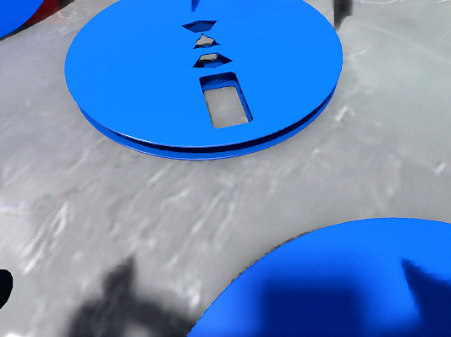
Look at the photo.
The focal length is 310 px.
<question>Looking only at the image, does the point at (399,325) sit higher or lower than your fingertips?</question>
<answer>Lower</answer>
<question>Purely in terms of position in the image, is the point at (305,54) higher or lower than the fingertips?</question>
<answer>Higher</answer>
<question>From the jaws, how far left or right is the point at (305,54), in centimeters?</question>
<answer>Right 4.1 cm</answer>
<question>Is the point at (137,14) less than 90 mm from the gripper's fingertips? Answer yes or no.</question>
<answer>No</answer>
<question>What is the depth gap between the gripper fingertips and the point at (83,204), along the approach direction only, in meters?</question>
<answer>0.067 m</answer>
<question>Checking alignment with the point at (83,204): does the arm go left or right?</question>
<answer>Left</answer>
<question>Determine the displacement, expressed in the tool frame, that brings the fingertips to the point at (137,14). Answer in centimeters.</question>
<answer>Left 7.4 cm, then up 10.7 cm, then forward 16.4 cm</answer>
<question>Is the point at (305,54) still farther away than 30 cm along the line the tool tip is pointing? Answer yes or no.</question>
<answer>No</answer>
